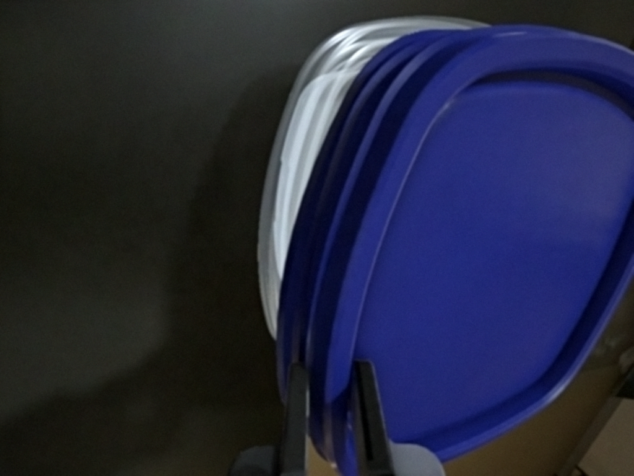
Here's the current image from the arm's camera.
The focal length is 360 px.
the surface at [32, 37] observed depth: 14.4 cm
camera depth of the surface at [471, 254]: 12.6 cm
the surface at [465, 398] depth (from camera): 16.4 cm
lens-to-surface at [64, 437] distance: 22.2 cm
